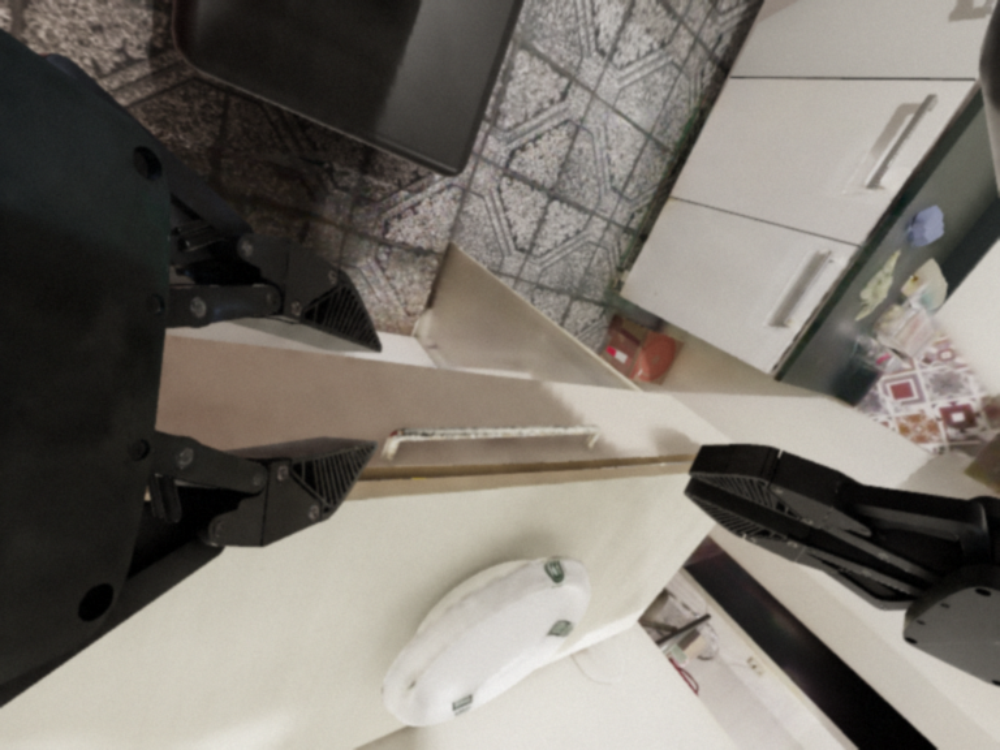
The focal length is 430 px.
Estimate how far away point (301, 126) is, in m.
1.018
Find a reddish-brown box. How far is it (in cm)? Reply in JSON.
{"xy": [624, 336], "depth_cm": 189.8}
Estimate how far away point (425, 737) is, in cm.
49.4
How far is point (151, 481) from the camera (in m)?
0.093
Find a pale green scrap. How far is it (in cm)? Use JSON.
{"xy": [882, 285], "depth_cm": 117.7}
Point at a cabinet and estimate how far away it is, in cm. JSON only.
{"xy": [729, 270], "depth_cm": 137.6}
